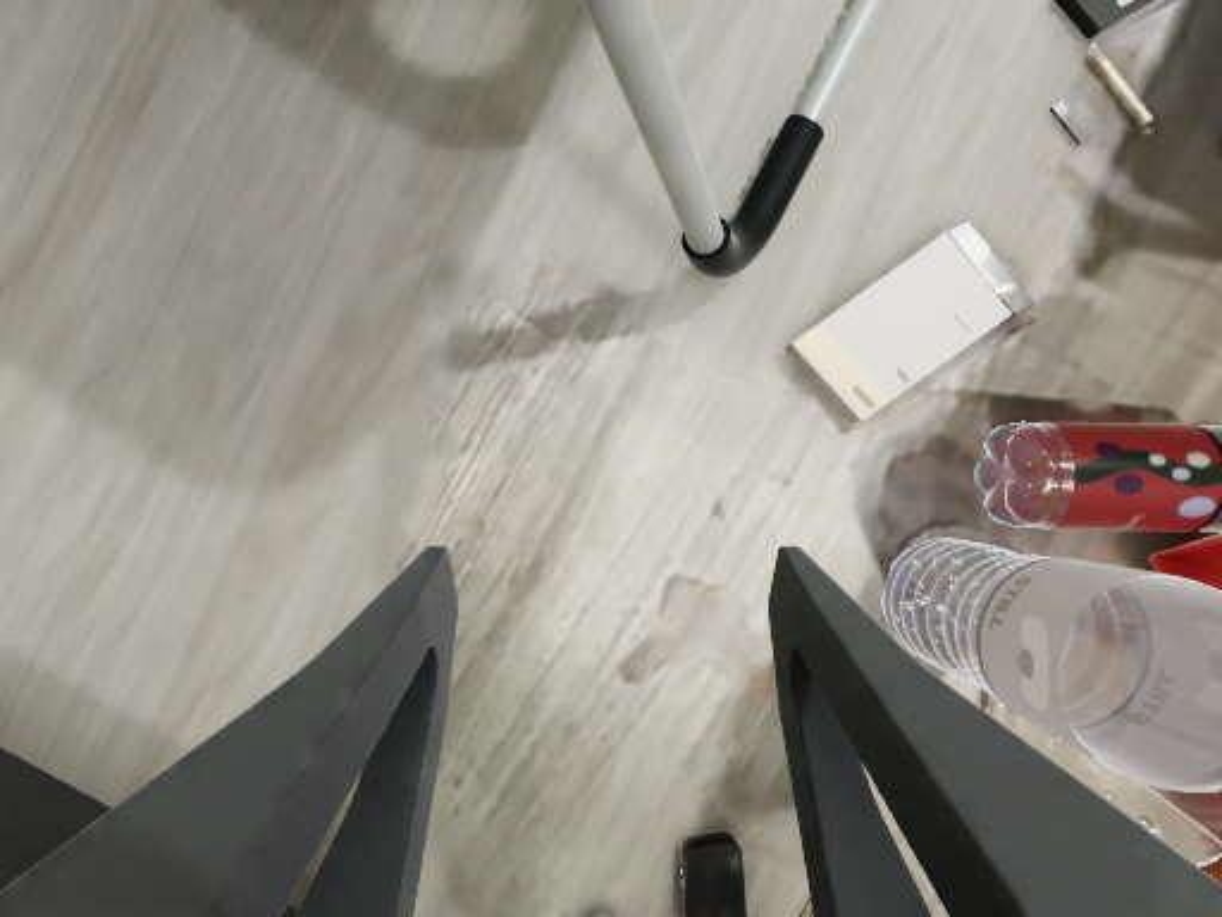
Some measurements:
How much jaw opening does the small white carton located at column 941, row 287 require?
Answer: around 2.0 in
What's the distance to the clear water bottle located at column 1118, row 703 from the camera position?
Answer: around 7.7 in
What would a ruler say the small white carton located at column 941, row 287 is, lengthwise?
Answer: around 4.2 in
